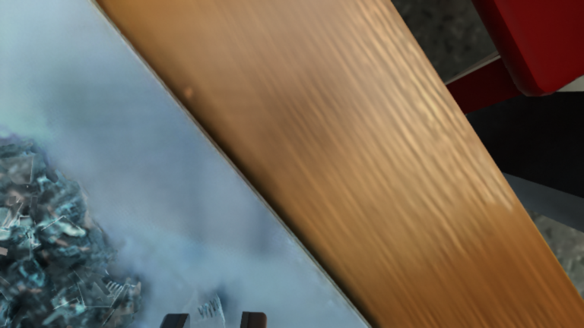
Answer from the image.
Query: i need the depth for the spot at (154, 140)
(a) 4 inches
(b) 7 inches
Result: b
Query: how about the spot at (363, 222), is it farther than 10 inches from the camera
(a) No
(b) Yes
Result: a
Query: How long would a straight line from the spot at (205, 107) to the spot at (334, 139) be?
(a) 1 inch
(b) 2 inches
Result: b
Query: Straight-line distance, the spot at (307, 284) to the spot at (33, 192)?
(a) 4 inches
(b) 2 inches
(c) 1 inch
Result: a
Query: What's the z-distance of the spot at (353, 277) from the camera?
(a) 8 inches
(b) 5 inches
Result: a
